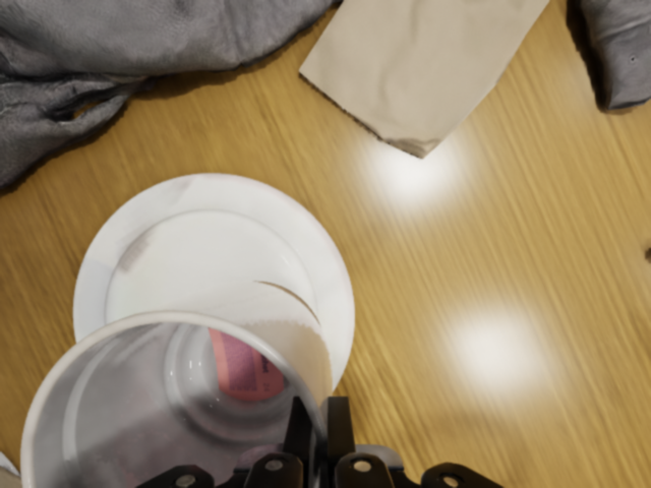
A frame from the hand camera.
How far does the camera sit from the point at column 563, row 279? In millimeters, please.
~250 millimetres

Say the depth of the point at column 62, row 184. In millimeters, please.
~259 millimetres

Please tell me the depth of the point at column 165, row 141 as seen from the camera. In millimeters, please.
~256 millimetres

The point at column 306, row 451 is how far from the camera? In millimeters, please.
~96 millimetres

